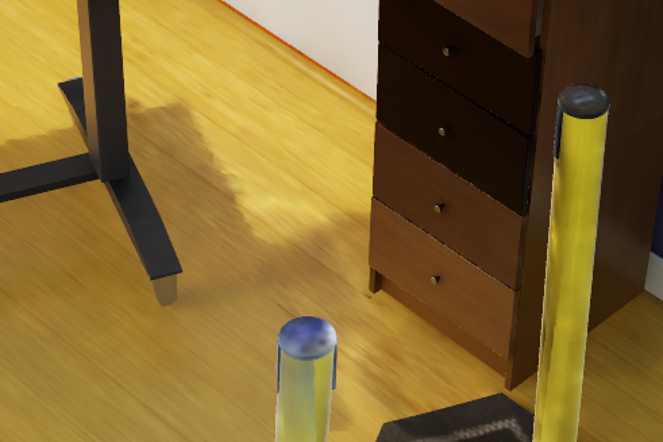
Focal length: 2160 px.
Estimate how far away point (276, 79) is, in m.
4.644
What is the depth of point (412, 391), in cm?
397.0
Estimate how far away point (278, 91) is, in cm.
461.3
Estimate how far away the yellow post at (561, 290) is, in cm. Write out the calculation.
Real size ~ 6.8 cm
Endpoints: (544, 289), (590, 294)
Apparent size = sqrt((590 - 544)**2 + (294 - 289)**2) = 46 px
Distance from the camera = focal length * real size / apparent size = 2160 * 6.8 / 46 = 319.3 cm
